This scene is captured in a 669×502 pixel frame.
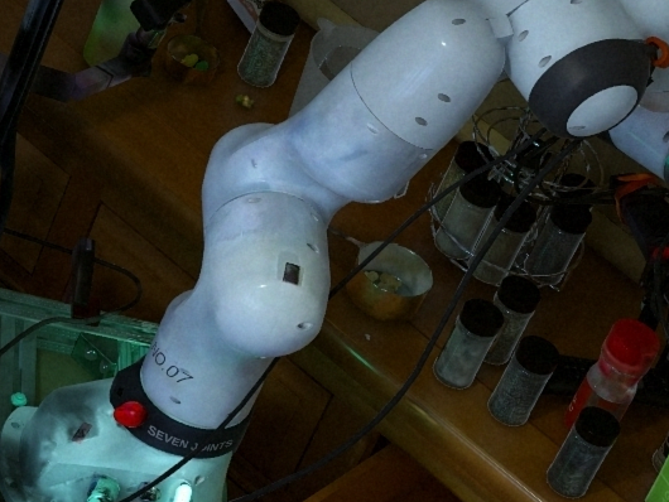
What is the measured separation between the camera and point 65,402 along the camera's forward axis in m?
2.915

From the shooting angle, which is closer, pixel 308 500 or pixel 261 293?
pixel 261 293

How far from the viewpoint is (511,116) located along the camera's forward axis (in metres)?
3.310

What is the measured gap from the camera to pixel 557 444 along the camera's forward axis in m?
3.156

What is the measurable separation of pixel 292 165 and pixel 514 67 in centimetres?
22.4

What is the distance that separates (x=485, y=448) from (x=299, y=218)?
0.483m

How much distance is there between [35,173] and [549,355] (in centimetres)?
65.3

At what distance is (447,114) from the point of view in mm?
2631

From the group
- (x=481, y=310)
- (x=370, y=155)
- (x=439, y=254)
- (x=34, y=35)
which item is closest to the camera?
(x=370, y=155)

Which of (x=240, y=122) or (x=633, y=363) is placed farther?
(x=240, y=122)

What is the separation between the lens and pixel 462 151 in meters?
3.296

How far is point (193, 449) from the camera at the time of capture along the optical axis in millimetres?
2863

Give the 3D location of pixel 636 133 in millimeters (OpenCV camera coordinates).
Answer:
(296, -116, 3011)

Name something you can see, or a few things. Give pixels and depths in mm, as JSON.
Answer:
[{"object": "spice bottle", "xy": [268, 51], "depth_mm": 3407}, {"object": "spice jar", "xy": [568, 473], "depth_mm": 3079}]

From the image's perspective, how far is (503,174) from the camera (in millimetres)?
3222

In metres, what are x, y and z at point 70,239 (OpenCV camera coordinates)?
(-0.293, -0.013, 3.417)

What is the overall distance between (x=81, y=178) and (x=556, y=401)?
0.585 metres

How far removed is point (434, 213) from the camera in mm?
3299
